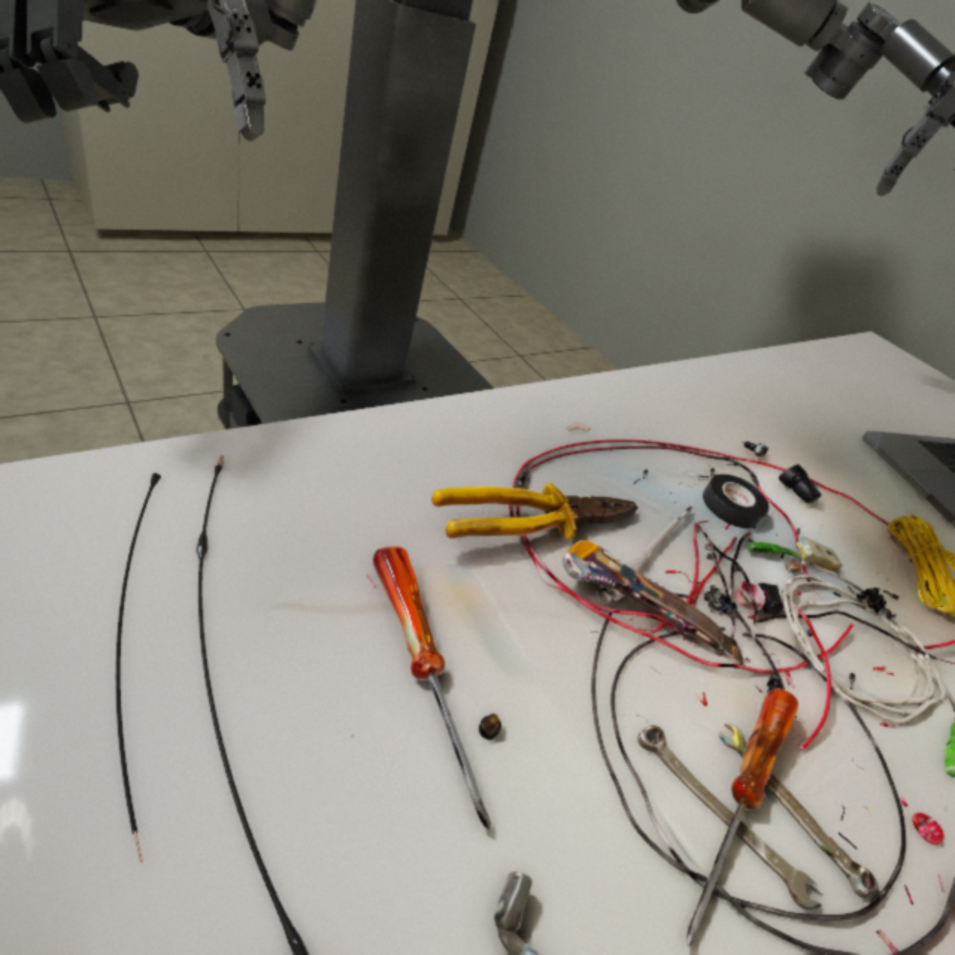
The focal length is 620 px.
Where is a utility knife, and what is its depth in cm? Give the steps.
Location: (581, 552)
Edge pixels: (567, 552), (722, 630)
Apparent span = sqrt((722 - 567)**2 + (630 - 552)**2) = 174 px
Actual span ~ 14.7 cm
Distance from the camera = focal length * actual span / apparent span = 620 * 14.7 / 174 = 52.4 cm
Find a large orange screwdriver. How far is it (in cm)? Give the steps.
Location: (411, 617)
Edge pixels: (386, 547), (480, 821)
Apparent span = sqrt((480 - 386)**2 + (821 - 547)**2) = 290 px
Actual span ~ 20.0 cm
Distance from the camera = focal length * actual span / apparent span = 620 * 20.0 / 290 = 42.8 cm
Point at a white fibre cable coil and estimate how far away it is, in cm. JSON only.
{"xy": [900, 630], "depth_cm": 60.0}
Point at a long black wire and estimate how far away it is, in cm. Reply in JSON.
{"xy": [288, 927], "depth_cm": 31.2}
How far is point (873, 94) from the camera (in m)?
1.641
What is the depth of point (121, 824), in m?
0.330
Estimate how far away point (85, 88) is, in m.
0.415
